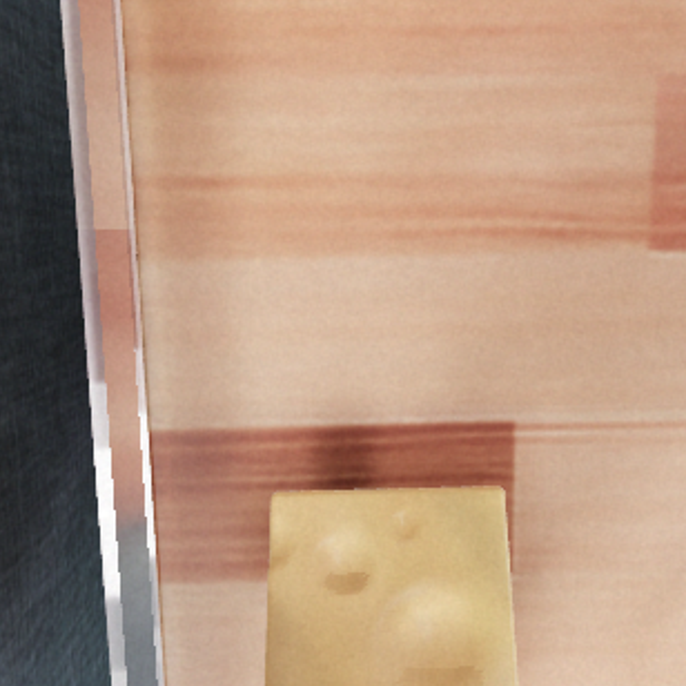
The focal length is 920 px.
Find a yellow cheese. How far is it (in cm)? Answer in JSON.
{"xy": [373, 609], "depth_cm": 14.1}
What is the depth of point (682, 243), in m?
0.164
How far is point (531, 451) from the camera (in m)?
0.172
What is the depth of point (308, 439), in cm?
17.1
